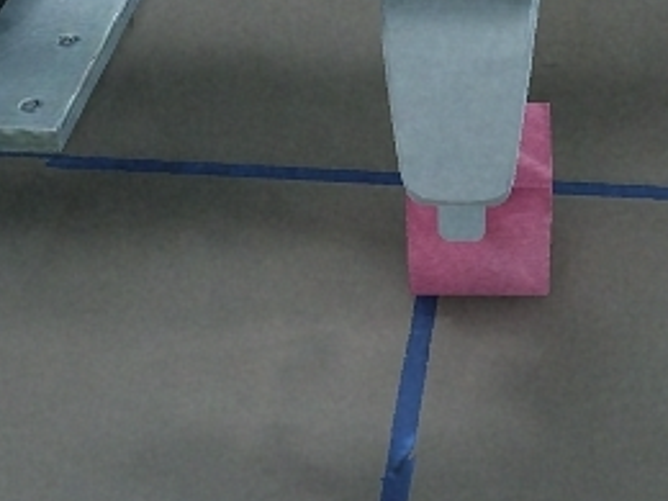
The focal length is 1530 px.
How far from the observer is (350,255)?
0.679 metres

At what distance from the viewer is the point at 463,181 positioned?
1.691 feet

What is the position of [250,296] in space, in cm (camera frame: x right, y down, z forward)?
(-3.6, 2.0, 66.3)

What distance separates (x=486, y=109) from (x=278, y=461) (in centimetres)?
17.0

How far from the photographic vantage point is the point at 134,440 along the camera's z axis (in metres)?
0.603

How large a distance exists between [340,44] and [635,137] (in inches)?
6.78

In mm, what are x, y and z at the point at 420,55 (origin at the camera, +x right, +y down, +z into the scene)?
(28, -63, 494)

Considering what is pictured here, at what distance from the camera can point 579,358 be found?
24.46 inches

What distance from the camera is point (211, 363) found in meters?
0.633

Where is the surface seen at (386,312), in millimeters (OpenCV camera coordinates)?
(22, 26, 650)

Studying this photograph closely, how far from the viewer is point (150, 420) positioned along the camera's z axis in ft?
2.004

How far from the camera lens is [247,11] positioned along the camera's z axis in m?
0.846

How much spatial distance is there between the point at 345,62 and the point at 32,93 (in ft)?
0.532

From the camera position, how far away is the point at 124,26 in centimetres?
83.8

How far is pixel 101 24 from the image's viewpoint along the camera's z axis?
81.6 cm

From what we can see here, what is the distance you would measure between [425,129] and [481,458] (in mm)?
144
